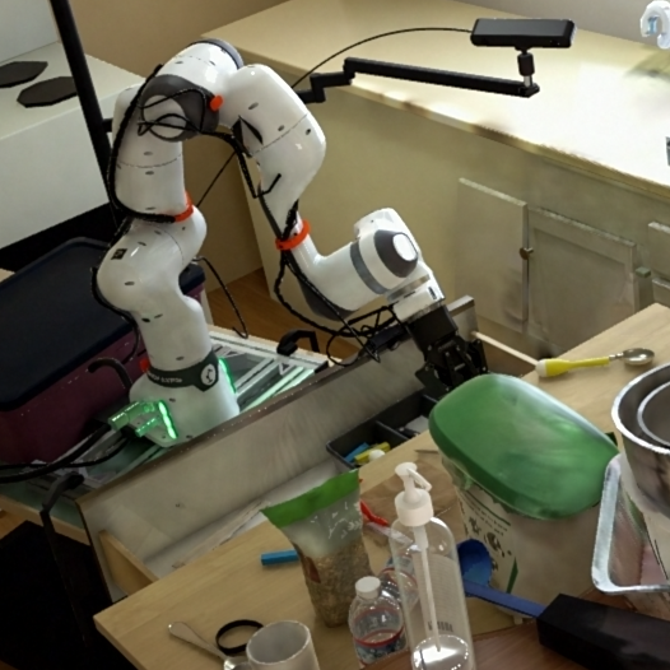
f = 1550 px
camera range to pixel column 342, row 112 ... 3.95 m
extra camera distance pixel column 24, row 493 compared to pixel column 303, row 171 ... 0.37 m
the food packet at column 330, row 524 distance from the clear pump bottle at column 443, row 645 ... 0.36 m
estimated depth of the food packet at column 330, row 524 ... 1.94 m
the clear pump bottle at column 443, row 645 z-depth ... 1.61 m
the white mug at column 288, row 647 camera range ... 1.90 m
